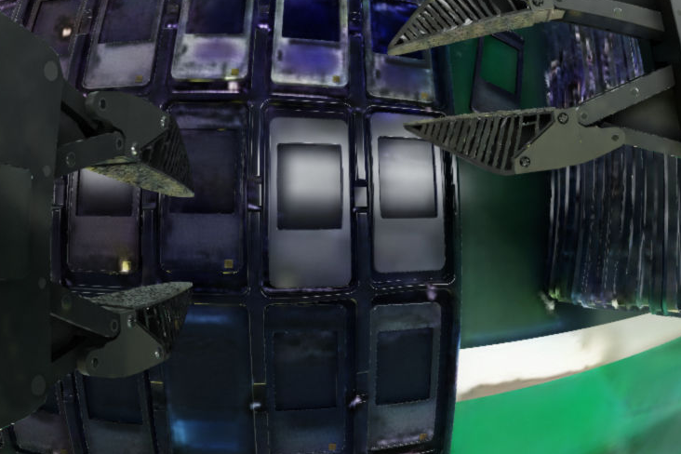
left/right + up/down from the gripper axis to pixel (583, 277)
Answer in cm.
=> Move 27.3 centimetres to the right and 3.1 centimetres down.
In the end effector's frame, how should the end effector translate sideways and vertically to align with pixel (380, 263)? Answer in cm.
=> To center pixel (380, 263) on the tool axis, the gripper moves 10.4 centimetres to the right and 1.4 centimetres down.
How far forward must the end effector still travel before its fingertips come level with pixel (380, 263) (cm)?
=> 6.2 centimetres along the approach axis.
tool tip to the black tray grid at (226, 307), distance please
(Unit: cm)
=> approx 5.8 centimetres
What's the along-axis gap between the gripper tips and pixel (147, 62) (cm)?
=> Something like 1.9 centimetres.
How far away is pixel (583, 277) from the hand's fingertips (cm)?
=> That's about 29.0 centimetres.
